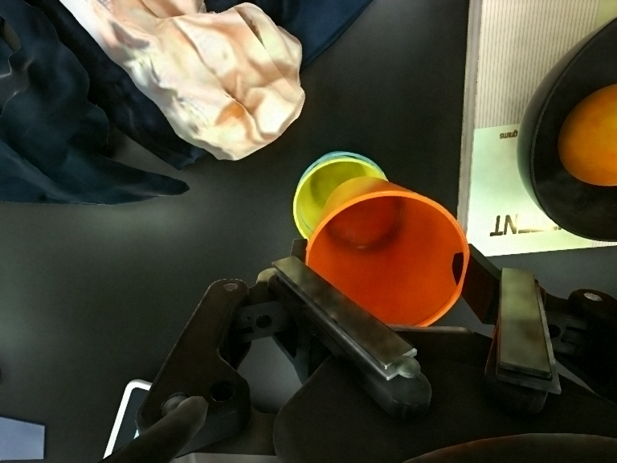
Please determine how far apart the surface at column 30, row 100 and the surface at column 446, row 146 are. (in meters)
0.365
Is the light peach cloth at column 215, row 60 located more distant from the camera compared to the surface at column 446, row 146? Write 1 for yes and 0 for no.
0
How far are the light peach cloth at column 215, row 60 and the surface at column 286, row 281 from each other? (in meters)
0.204
